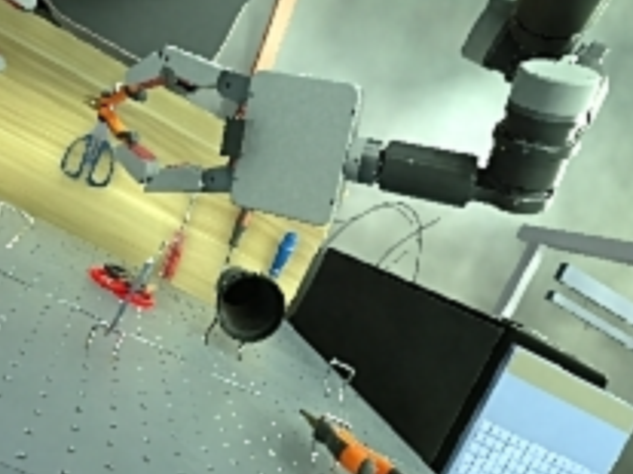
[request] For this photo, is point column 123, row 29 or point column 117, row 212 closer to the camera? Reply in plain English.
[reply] I'd say point column 117, row 212.
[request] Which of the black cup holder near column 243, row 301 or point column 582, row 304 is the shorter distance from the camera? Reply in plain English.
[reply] The black cup holder near column 243, row 301 is closest.
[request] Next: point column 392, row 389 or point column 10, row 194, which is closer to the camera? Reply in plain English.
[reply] It looks like point column 10, row 194 is nearer.
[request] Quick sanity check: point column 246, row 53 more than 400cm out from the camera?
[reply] no
